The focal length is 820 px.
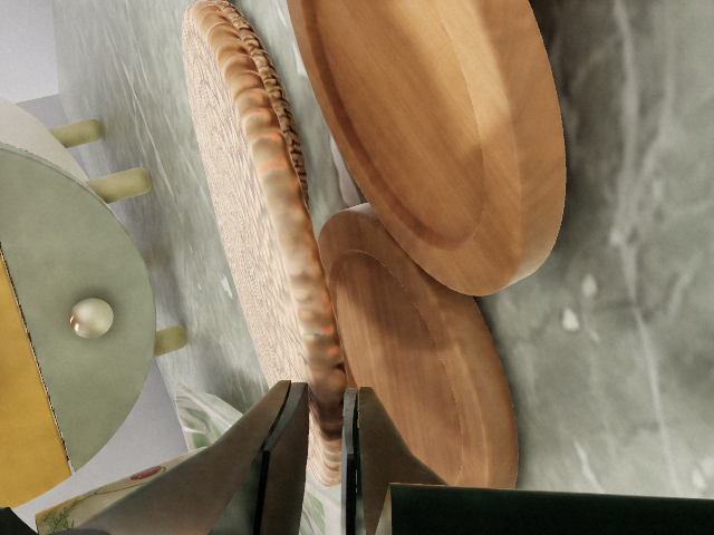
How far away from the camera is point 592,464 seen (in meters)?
0.164

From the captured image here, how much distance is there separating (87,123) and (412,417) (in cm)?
43.8

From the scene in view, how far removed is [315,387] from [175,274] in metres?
0.377

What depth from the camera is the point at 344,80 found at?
0.600 feet

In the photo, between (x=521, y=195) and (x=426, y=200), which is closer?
(x=521, y=195)

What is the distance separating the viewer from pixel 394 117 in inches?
6.50

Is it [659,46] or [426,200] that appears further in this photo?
[426,200]

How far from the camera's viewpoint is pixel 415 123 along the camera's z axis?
0.157m

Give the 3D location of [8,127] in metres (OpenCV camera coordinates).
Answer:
(-0.202, -0.081, 0.474)

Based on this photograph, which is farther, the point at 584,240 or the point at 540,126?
the point at 584,240

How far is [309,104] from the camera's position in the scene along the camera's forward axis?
0.235m

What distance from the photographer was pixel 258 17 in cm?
25.0

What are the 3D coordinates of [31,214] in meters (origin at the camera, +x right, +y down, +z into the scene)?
(-0.174, -0.028, 0.438)

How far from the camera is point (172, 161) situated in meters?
0.416

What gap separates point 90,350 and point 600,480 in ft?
1.253

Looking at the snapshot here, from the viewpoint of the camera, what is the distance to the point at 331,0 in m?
0.168

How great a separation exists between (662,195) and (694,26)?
2.6 cm
